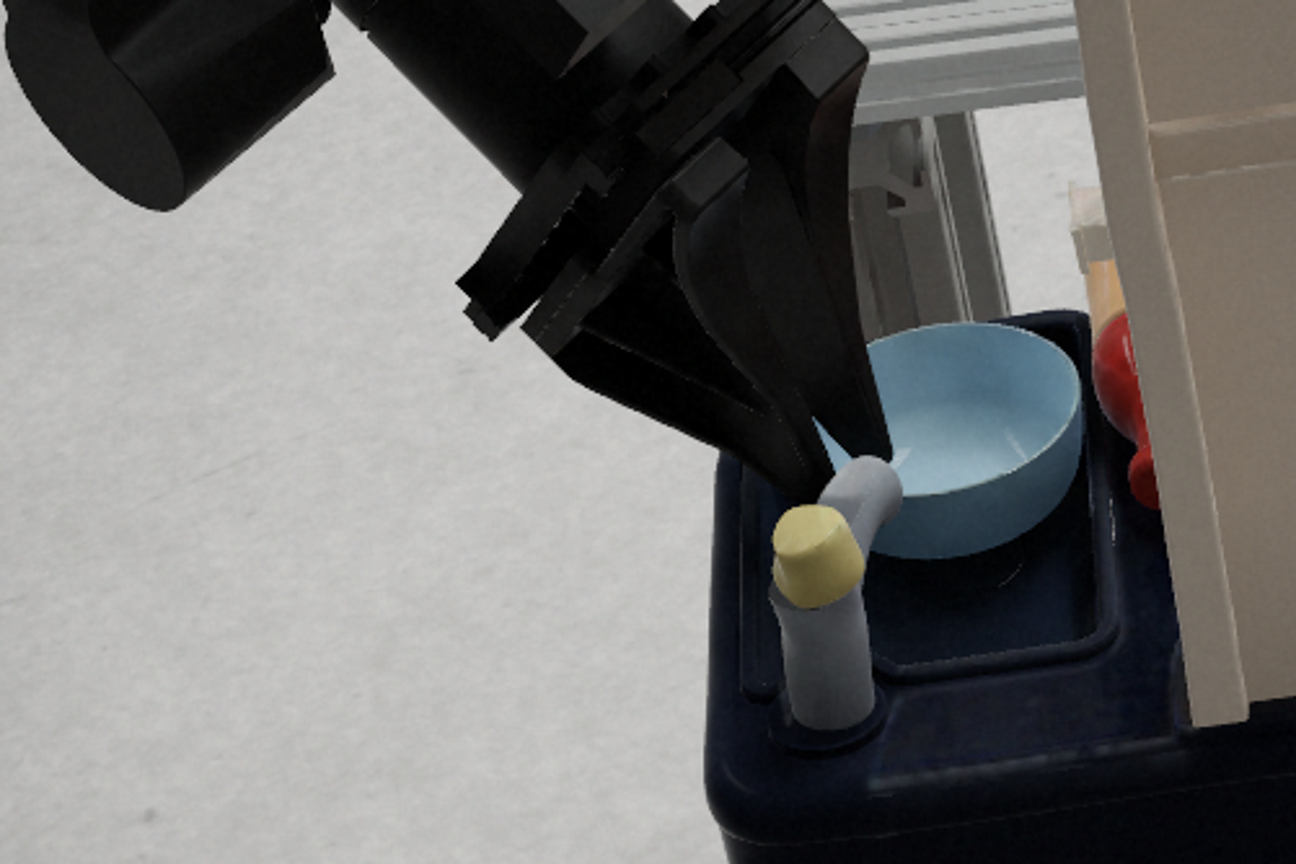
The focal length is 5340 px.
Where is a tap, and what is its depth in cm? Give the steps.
Pixel: (829, 614)
Endpoints: (808, 726), (845, 466)
Apparent size = √((845 - 808)² + (726 - 466)²) = 263 px
Actual size ≈ 6.3 cm
Depth = focal length · actual size / apparent size = 5340 · 6.3 / 263 = 127.9 cm
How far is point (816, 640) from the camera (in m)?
1.206
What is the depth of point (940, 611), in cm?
129.6
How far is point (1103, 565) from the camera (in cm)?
125.5
